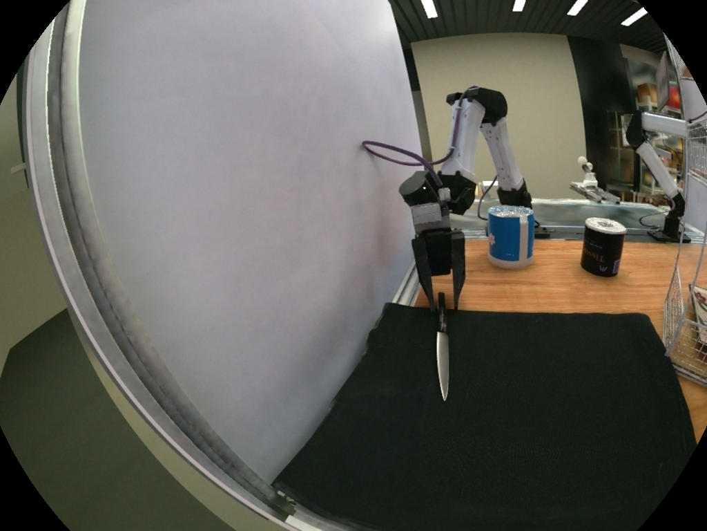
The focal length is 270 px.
Operator: Find the depth of the surface at <275, 146>.
(A) 0.495m
(B) 0.993m
(C) 1.994m
(D) 0.247m
Robot: (D)
Operator: Find the depth of the paper towel roll at pixel <609, 243>.
(A) 0.766m
(B) 3.445m
(C) 1.624m
(D) 0.361m
Robot: (D)
Operator: Find the depth of the knife at pixel <442, 327>.
(A) 0.378m
(B) 0.778m
(C) 0.089m
(D) 0.184m
Robot: (A)
